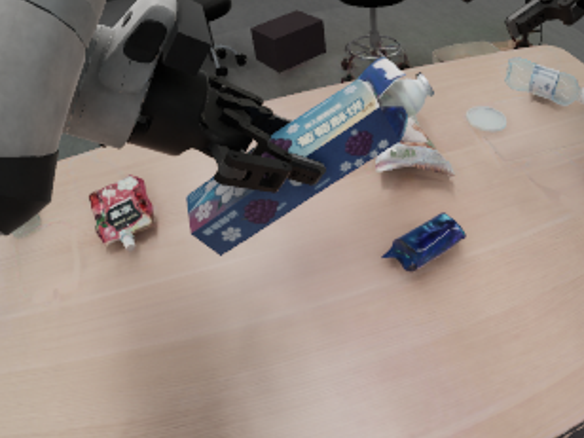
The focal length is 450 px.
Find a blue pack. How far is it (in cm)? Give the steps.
Location: (414, 241)
Edges: (398, 259), (456, 223)
Apparent size = √((456 − 398)² + (259 − 223)²) = 68 px
Physical size ≈ 8.4 cm
Depth = focal length × physical size / apparent size = 450 × 8.4 / 68 = 55.6 cm
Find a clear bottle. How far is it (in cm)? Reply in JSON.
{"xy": [516, 69], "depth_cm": 74.4}
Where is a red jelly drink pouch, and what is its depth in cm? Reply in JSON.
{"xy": [127, 203], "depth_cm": 61.6}
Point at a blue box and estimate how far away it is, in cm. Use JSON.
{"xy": [347, 114], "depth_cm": 39.3}
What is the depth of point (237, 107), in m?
0.381
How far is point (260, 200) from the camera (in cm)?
40.5
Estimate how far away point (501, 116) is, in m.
0.730
